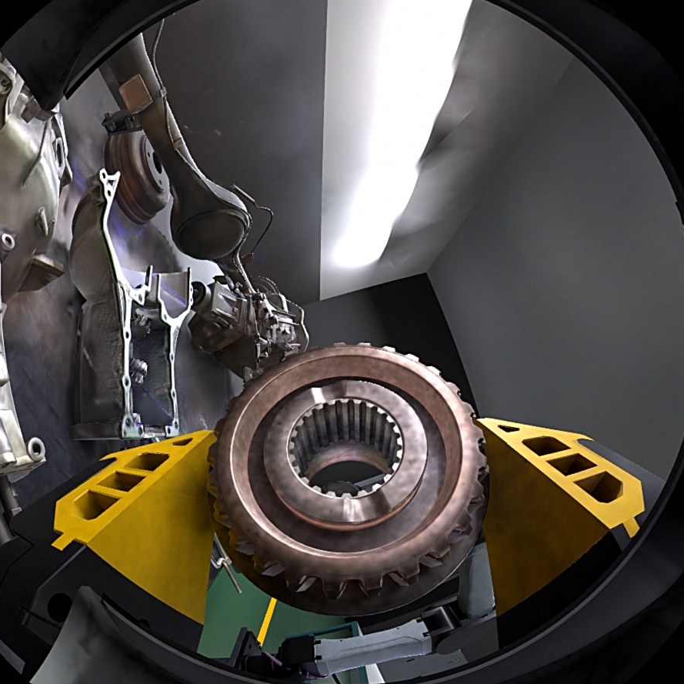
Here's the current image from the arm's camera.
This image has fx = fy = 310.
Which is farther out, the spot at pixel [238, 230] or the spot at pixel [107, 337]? the spot at pixel [238, 230]
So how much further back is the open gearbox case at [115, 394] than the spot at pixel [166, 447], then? ~179 millimetres
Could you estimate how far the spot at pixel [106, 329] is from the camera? ~272 millimetres
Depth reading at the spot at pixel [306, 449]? ~87 millimetres
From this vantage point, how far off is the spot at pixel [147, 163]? ~496 millimetres
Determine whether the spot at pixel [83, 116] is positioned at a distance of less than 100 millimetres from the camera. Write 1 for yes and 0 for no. 0
